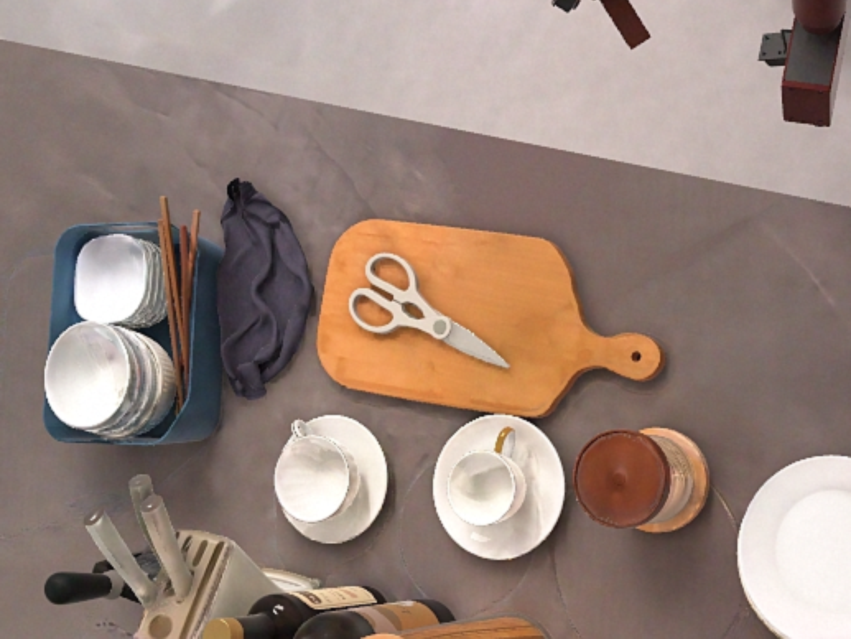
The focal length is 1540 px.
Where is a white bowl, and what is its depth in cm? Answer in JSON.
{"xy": [79, 368], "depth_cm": 169.5}
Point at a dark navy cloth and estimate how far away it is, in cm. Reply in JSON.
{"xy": [270, 259], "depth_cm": 170.2}
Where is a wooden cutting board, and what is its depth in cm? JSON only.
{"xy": [532, 290], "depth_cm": 157.1}
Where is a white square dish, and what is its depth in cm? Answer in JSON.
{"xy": [114, 282], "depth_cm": 173.6}
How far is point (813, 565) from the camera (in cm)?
142.1
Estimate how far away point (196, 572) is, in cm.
149.7
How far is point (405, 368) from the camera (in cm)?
161.9
